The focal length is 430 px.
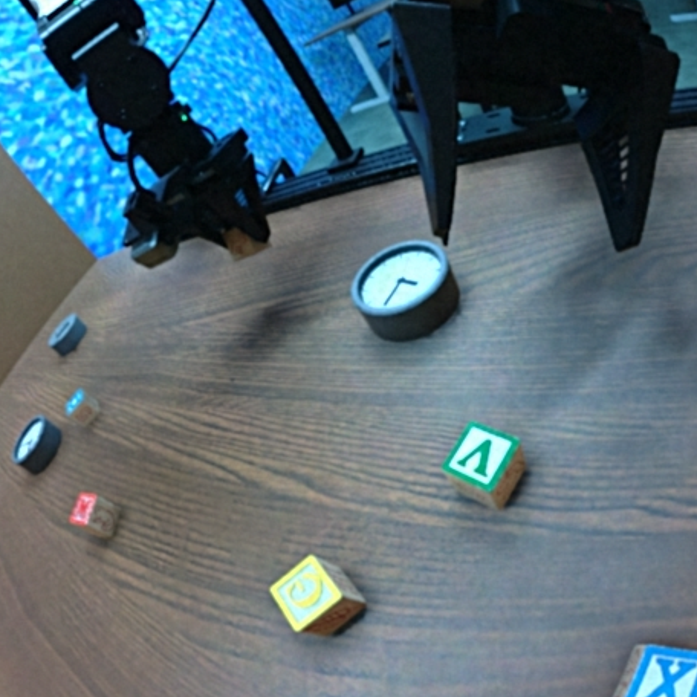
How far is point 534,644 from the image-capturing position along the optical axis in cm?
14.8

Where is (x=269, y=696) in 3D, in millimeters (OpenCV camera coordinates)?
(-38, 191, 177)

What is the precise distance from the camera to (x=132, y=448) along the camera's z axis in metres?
0.373

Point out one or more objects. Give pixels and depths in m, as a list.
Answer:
- clock [419, 277]: 0.300 m
- block [479, 476]: 0.187 m

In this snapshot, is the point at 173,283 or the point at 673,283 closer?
the point at 673,283

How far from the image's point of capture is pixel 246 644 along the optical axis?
0.669ft

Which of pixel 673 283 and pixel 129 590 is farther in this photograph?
pixel 129 590

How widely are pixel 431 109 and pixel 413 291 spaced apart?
0.586ft

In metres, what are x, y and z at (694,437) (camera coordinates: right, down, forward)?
(0.176, 0.050, 0.165)

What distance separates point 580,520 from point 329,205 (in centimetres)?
44.3

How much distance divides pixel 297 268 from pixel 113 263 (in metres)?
0.643

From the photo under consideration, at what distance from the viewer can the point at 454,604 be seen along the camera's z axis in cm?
17.8

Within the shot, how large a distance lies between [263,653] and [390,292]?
251 millimetres

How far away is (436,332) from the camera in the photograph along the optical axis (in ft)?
0.975

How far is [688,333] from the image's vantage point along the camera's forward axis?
0.197 meters

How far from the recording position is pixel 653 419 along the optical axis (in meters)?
0.184

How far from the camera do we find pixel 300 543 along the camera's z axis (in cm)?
23.8

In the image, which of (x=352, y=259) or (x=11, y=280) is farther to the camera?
(x=11, y=280)
